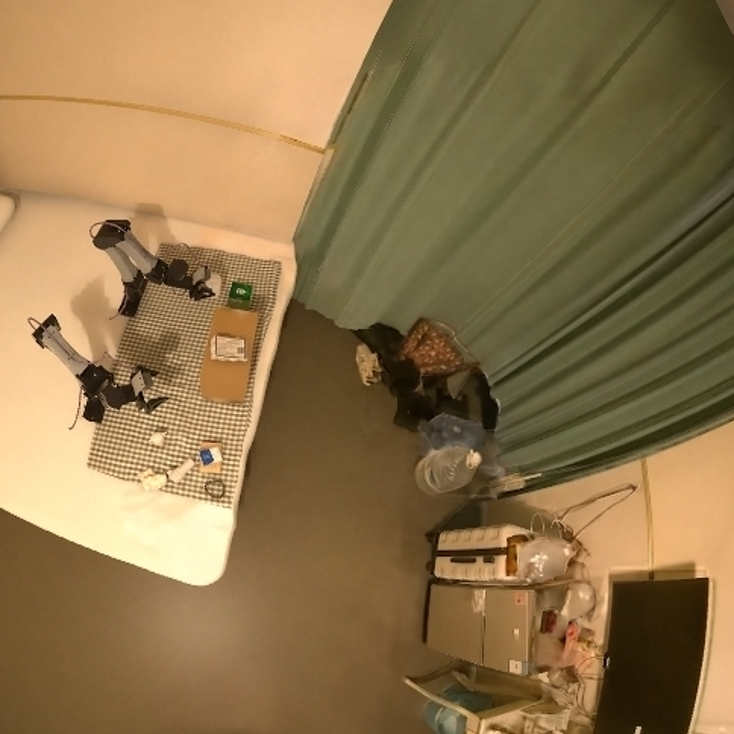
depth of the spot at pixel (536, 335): 2.246 m
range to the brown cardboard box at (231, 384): 1.180 m
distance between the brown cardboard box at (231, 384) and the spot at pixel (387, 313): 1.291 m
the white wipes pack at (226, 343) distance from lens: 1.146 m
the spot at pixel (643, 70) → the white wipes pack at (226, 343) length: 1.819 m
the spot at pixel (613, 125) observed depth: 1.032 m
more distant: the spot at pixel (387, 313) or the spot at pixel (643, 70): the spot at pixel (387, 313)
